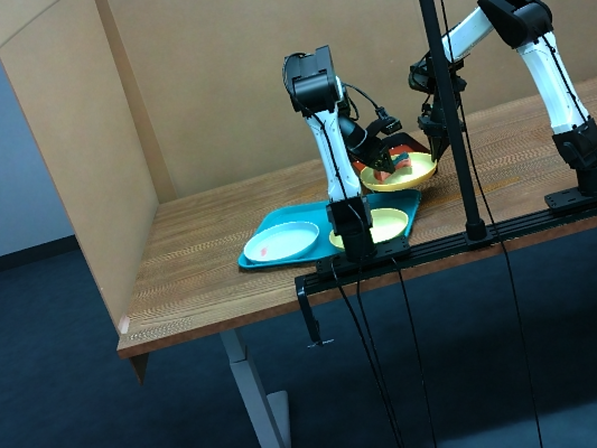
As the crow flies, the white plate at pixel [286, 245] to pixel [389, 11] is 2.5 ft.
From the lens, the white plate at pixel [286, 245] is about 7.0 ft away.
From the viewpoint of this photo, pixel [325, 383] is 9.5 ft away.
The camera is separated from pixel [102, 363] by 11.3 ft.
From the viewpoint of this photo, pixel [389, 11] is 8.1 ft away.
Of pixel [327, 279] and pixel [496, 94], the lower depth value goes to pixel [327, 279].
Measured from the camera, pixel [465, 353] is 9.3 ft away.
